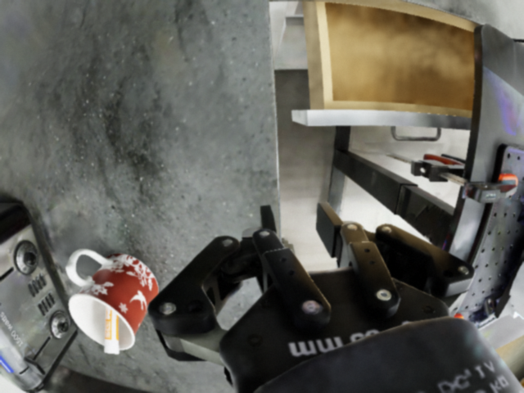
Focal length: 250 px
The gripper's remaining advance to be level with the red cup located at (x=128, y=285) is 0.06 m.
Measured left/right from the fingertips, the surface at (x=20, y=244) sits 0.37 m left.
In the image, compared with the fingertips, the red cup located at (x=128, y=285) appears lower.
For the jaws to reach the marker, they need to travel 0.20 m left, 0.16 m down and 0.02 m forward.
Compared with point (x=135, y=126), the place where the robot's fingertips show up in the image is lower.
